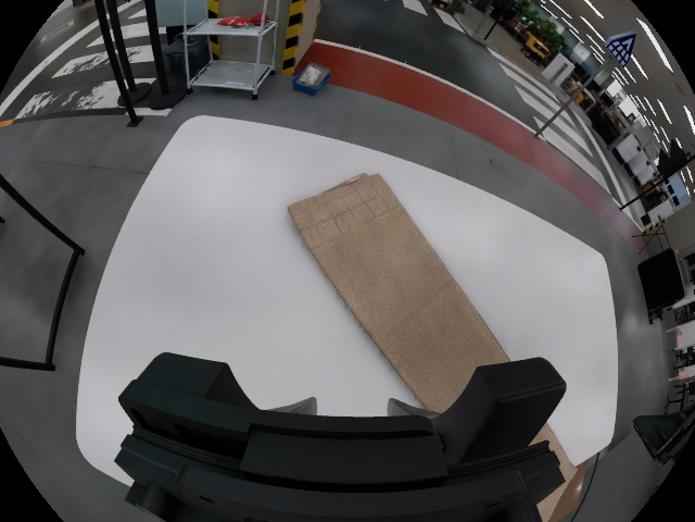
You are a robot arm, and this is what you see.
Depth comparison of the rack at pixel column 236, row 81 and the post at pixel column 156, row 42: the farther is the rack.
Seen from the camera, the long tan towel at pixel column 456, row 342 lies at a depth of 0.342 meters.
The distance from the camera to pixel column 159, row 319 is 0.265 meters.
